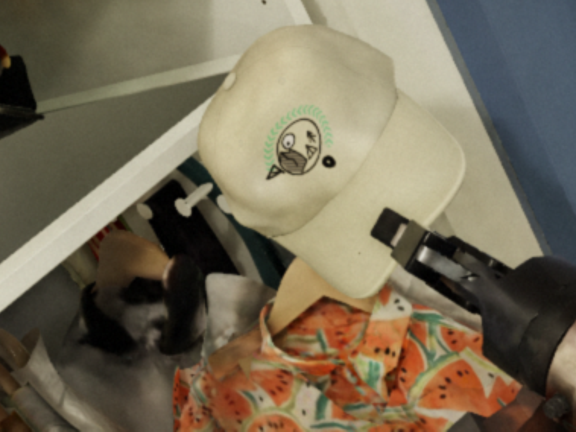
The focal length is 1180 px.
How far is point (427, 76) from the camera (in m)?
1.037
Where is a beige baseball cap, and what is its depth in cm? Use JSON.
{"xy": [329, 122], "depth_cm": 81.3}
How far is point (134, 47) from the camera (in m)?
1.231
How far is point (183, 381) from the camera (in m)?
1.308
